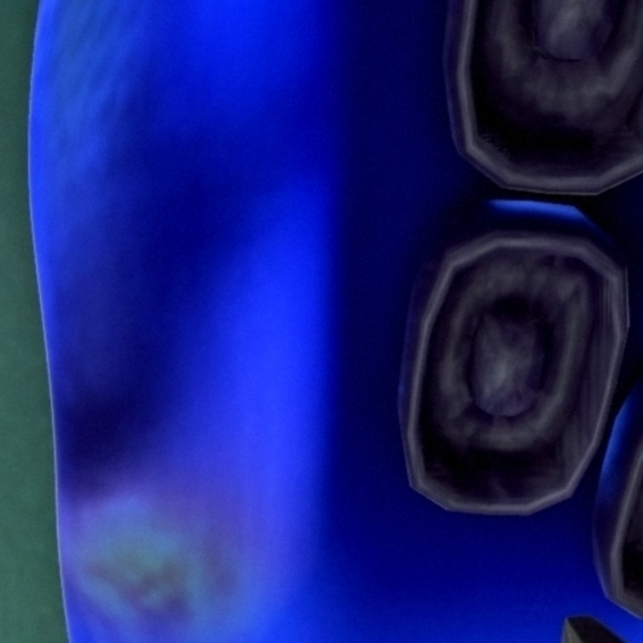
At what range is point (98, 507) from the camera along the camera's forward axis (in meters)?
0.18

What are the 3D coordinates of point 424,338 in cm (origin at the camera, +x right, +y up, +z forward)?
(1.5, -0.3, 15.2)

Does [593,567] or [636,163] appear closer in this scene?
[636,163]

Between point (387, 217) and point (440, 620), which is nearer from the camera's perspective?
point (387, 217)

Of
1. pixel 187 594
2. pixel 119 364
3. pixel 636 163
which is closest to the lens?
pixel 636 163

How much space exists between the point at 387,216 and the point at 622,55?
39mm

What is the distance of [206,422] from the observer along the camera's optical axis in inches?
6.66

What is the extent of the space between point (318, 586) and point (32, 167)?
8.9 cm

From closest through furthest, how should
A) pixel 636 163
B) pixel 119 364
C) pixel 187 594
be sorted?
pixel 636 163
pixel 119 364
pixel 187 594

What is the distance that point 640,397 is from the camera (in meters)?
0.17

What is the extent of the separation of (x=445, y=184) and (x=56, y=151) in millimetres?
56

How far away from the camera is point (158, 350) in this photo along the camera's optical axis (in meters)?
0.16

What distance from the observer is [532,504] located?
6.50 inches

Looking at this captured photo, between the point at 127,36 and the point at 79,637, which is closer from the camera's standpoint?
the point at 127,36

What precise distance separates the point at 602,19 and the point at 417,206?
3.7 centimetres

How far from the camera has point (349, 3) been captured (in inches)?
5.73

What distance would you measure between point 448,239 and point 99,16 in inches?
2.19

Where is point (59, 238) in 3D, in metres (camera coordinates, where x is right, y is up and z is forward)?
(-0.038, 0.012, 0.156)

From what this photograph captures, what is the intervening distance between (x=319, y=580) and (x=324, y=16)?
0.10 meters

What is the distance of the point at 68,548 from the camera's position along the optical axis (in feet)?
0.60

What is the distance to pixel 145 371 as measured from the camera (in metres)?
0.16

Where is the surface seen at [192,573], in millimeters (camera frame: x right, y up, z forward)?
(-23, -44, 181)

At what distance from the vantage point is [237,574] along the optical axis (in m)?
0.19
